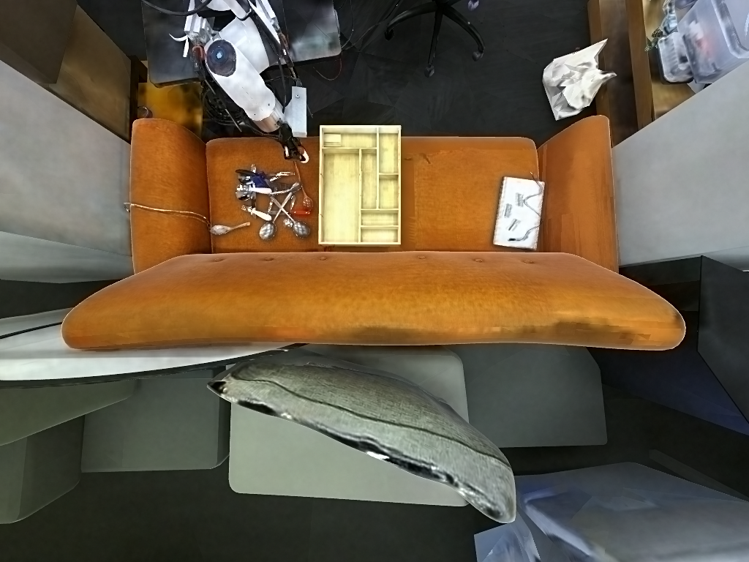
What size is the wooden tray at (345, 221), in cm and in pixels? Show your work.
Actual size ≈ 46.1 cm
Edge pixels: (359, 125), (359, 247)
Size in pixels = 247 − 125 = 122 px
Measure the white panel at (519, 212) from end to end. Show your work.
Actual size ≈ 30.6 cm
Edge pixels: (515, 248), (524, 179)
Size in pixels = √((524 − 515)² + (248 − 179)²) = 70 px
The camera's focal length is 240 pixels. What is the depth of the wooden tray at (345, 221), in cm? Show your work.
Distance from the camera = focal length × actual size ÷ size in pixels = 240 × 46.1 ÷ 122 = 90.7 cm
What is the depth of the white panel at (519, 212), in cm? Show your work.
Distance from the camera = focal length × actual size ÷ size in pixels = 240 × 30.6 ÷ 70 = 104.9 cm
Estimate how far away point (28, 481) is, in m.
0.757
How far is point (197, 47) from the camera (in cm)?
73.2
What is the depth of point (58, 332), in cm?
79.5
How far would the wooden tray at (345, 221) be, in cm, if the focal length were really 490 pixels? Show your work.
Distance from the camera = focal length × actual size ÷ size in pixels = 490 × 46.1 ÷ 122 = 185.2 cm
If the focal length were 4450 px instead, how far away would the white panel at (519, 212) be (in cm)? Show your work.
Distance from the camera = focal length × actual size ÷ size in pixels = 4450 × 30.6 ÷ 70 = 1945.3 cm
